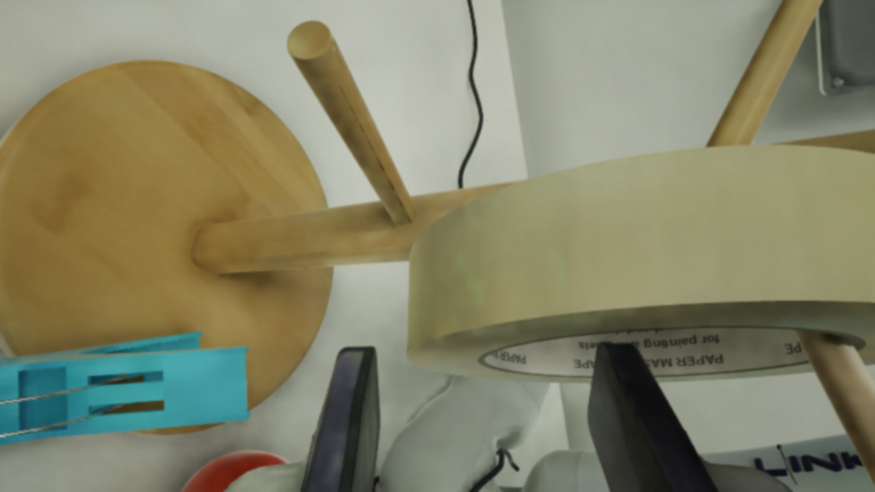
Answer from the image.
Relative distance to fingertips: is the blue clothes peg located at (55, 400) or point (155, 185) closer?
Pretty sure it's the blue clothes peg.
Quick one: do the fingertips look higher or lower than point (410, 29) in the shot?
In the shot, the fingertips appear lower than point (410, 29).
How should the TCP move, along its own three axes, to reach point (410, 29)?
Travel 31 millimeters left, 48 millimeters up and 366 millimeters forward.
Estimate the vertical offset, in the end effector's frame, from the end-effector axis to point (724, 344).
The gripper's vertical error to point (724, 344), expressed in its own frame, is 20 millimeters down.
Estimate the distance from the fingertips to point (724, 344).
approx 85 millimeters
